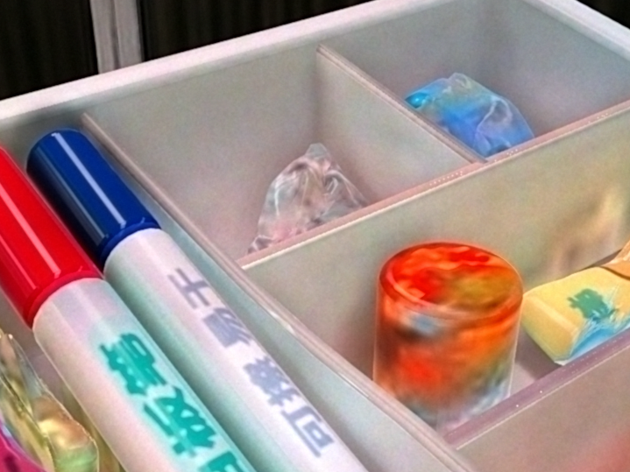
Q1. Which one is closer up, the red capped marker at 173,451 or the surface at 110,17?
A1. red capped marker at 173,451

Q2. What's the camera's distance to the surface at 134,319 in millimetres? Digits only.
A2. 148

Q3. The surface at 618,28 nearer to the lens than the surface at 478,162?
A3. no

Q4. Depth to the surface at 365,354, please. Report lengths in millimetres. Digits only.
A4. 190

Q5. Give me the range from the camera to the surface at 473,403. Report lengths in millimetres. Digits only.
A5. 171

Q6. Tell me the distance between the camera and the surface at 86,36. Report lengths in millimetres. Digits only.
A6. 960

